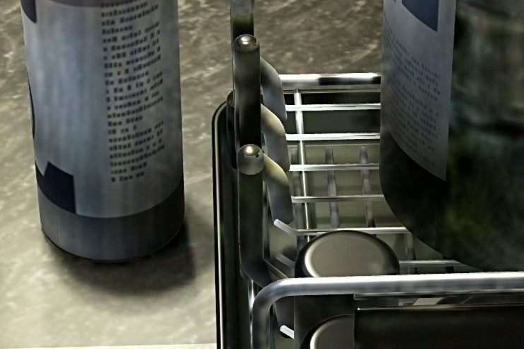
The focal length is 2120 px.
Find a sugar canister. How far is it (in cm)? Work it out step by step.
Pixel: (113, 114)
Opposite edges: (30, 112), (181, 104)
Size in the image = sqrt((181 - 30)^2 + (112 - 104)^2) = 151 px
Real size: about 7.3 cm
Distance = focal length * real size / size in the image = 2120 * 7.3 / 151 = 102.5 cm
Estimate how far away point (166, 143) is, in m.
1.040
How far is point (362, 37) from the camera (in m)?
1.222
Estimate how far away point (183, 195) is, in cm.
108.5
